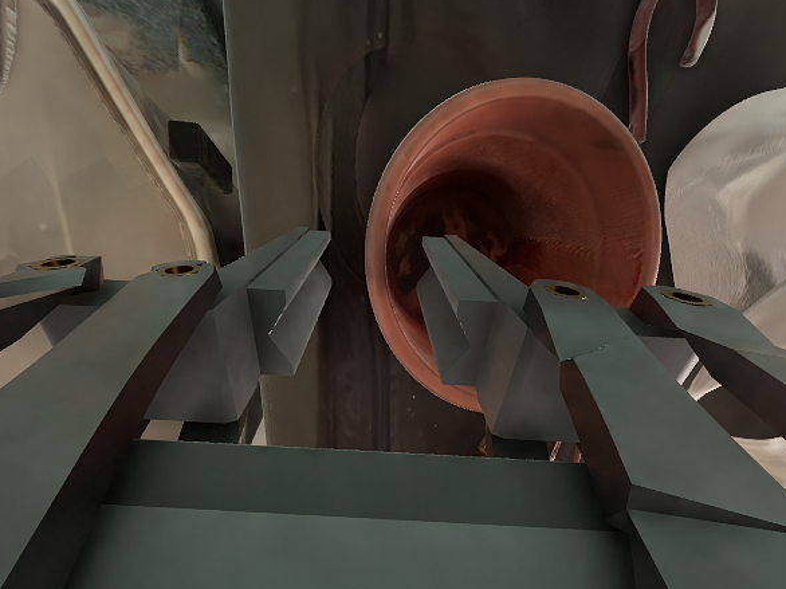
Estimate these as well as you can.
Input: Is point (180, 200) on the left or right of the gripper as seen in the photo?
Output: left
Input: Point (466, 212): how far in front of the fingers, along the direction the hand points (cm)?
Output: 7.6 cm
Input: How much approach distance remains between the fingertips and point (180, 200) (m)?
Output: 0.109 m
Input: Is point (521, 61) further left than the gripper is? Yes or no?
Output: no
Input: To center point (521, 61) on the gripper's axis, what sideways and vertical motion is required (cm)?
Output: right 8.1 cm, then up 8.6 cm
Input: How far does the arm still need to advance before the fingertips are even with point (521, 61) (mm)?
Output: 110 mm
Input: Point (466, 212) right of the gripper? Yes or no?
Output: yes
